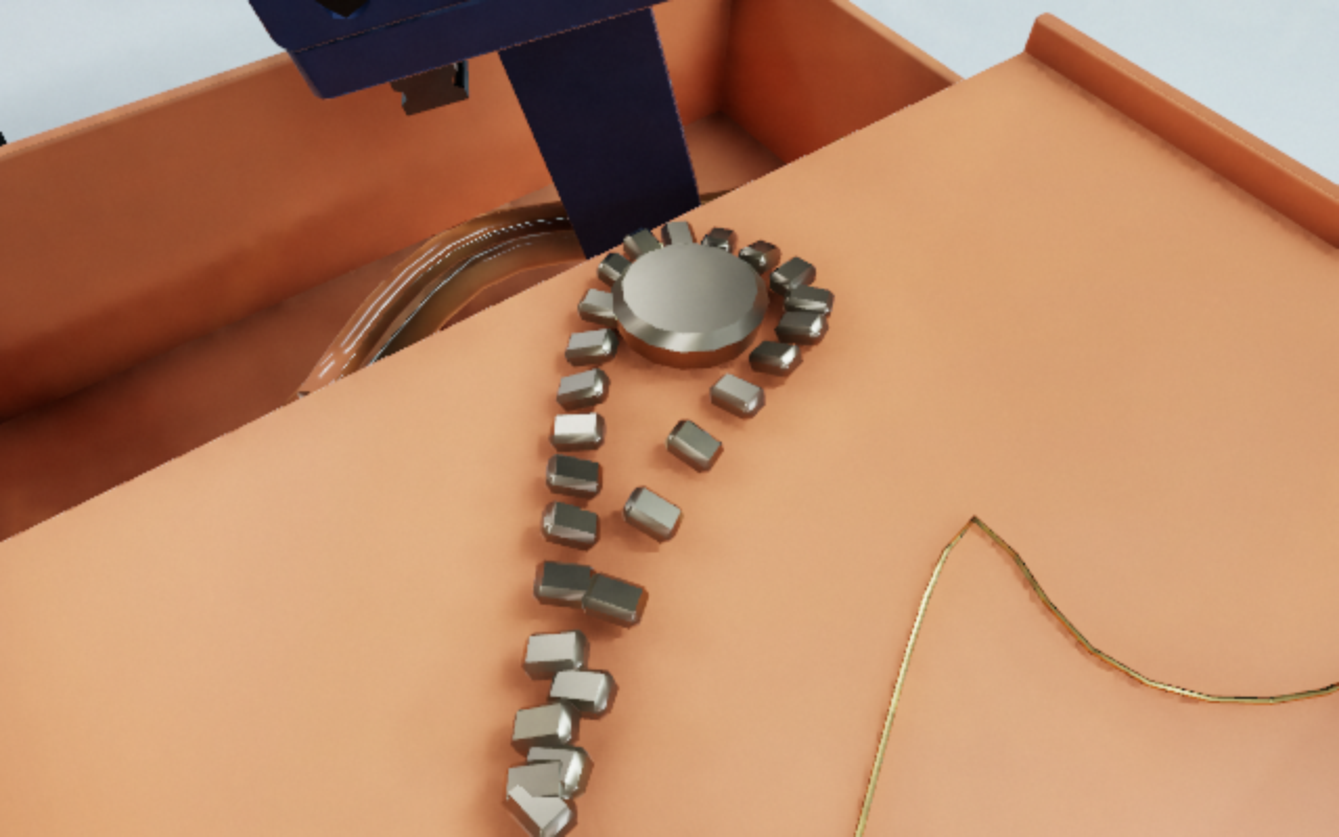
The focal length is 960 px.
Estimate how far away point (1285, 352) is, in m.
0.163
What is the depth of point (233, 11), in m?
0.345
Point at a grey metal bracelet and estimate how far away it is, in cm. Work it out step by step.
Position in the image: (666, 321)
Edges: (596, 274), (828, 327)
Apparent span = √((828 - 596)² + (327 - 274)²) = 238 px
Real span ≈ 3.9 cm
Depth = focal length · real span / apparent span = 960 · 3.9 / 238 = 15.7 cm
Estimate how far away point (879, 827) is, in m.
0.115
